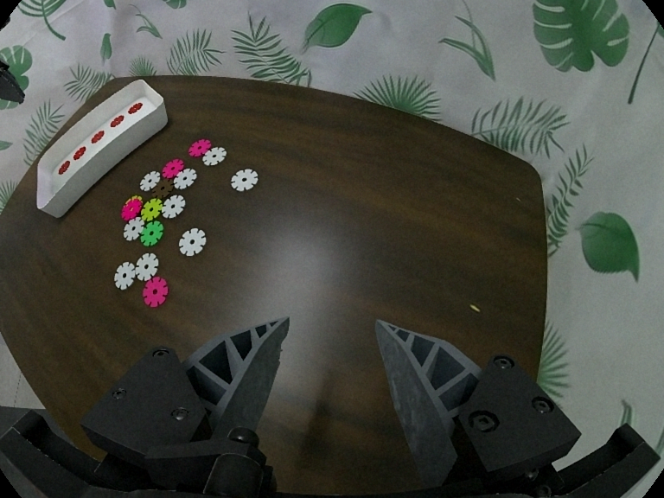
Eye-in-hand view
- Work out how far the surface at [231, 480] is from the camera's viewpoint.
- 18 mm.
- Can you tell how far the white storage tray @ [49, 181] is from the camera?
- 299 mm.
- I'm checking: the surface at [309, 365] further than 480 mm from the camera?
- No.
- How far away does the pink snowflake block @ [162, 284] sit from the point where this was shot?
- 242 mm.
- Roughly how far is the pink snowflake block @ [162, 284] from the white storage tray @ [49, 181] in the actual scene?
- 383 mm.
